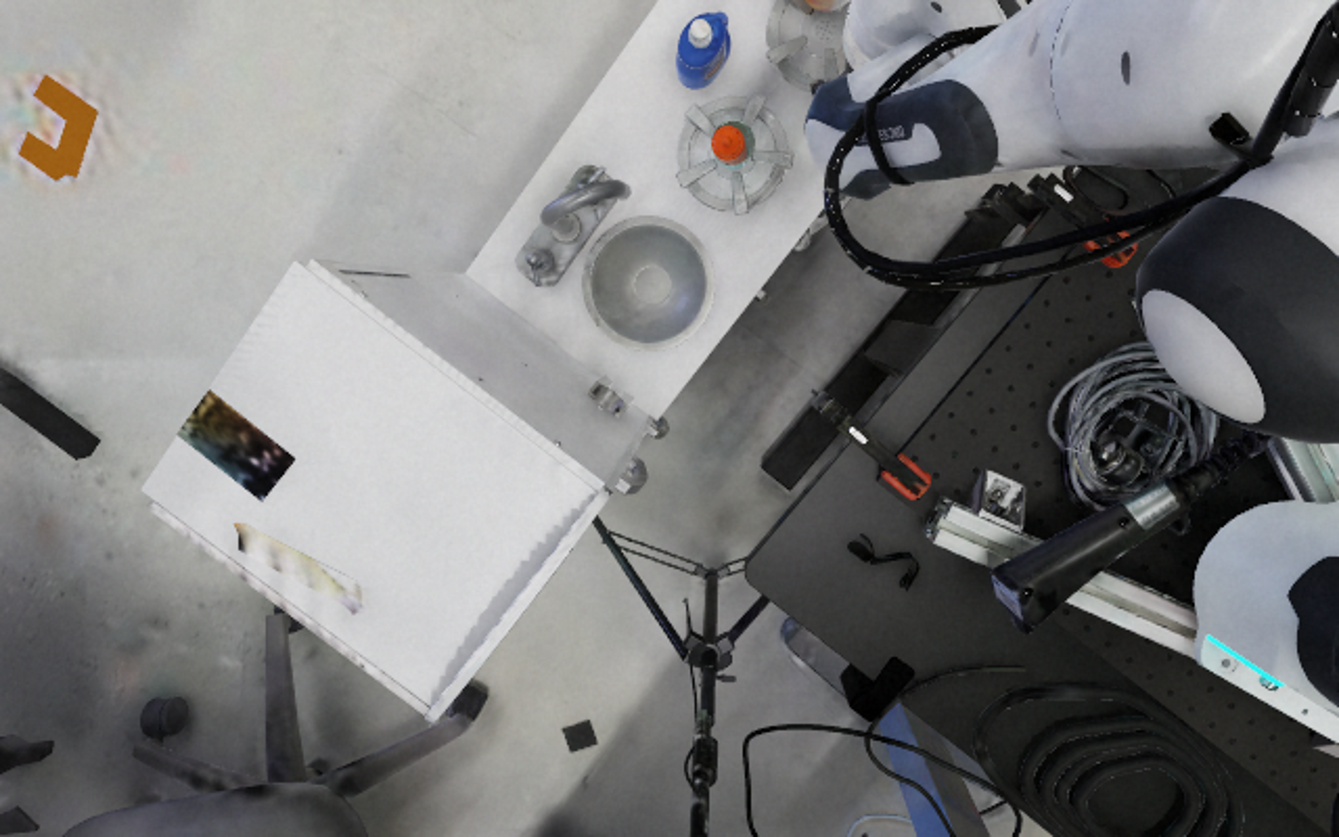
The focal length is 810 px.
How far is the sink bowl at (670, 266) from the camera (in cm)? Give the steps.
True size ≈ 16.3 cm
Edge pixels: (648, 216), (648, 351)
Apparent size = 351 - 216 = 135 px
Depth = focal length * true size / apparent size = 810 * 16.3 / 135 = 97.8 cm
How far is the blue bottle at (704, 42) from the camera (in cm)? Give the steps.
True size ≈ 8.5 cm
Edge pixels: (704, 12), (704, 87)
Apparent size = 87 - 12 = 75 px
Depth = focal length * true size / apparent size = 810 * 8.5 / 75 = 91.8 cm
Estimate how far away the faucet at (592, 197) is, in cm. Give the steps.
True size ≈ 9.2 cm
Edge pixels: (546, 225), (621, 181)
Apparent size = sqrt((621 - 546)^2 + (225 - 181)^2) = 87 px
Depth = focal length * true size / apparent size = 810 * 9.2 / 87 = 85.7 cm
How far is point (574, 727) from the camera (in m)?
1.585
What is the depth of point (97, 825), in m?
1.159
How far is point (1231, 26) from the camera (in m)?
0.317
